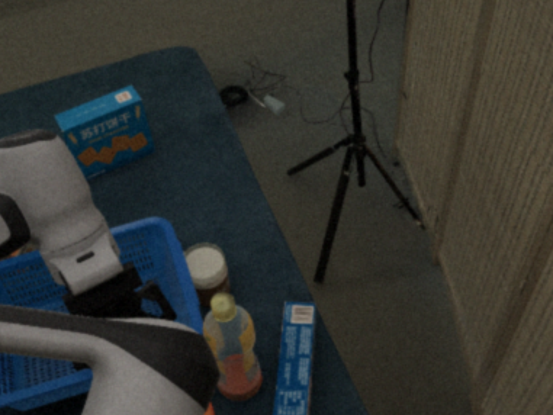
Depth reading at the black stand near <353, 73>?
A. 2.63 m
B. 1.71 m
B.

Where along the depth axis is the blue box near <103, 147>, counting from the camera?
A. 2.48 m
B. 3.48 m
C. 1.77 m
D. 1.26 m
D.

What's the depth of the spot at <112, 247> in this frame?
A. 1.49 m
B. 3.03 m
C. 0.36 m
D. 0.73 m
D.

